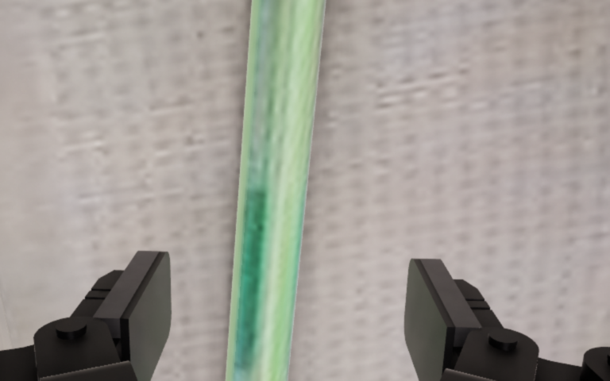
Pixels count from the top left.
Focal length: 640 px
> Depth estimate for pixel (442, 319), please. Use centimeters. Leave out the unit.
12.1
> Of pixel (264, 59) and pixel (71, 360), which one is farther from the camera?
pixel (264, 59)
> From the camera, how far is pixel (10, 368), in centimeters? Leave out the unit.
10.7
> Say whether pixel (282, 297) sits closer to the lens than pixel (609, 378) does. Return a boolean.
false
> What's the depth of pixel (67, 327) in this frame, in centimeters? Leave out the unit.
10.8
